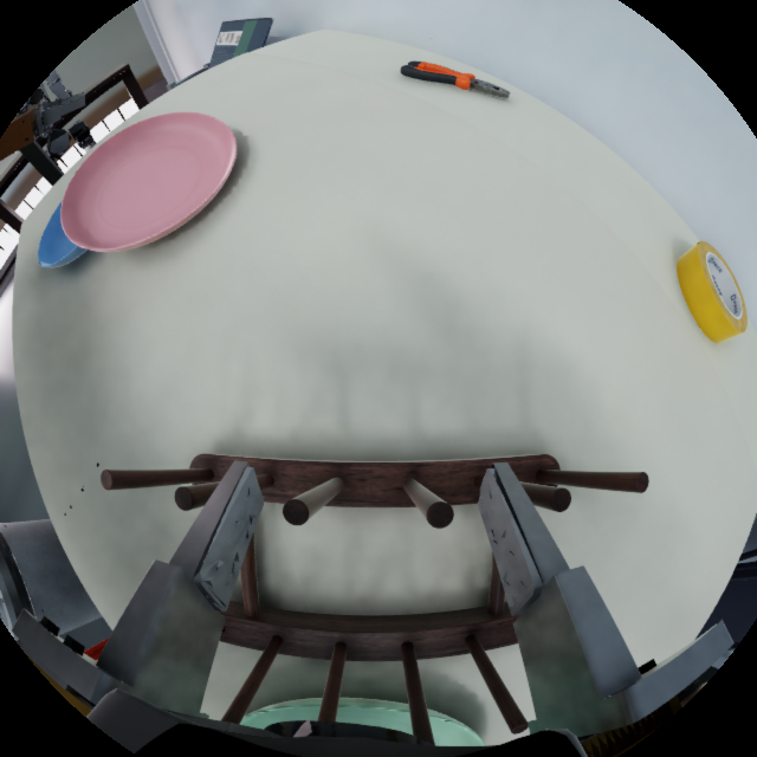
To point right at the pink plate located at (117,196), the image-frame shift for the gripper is up.
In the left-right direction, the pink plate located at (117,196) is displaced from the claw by twenty-six centimetres to the left.
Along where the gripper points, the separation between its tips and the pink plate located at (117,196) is nineteen centimetres.
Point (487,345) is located fourteen centimetres from the end effector's fingertips.
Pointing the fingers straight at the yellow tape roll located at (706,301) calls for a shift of thirty-three centimetres to the right and six centimetres up.
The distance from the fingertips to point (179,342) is nineteen centimetres.
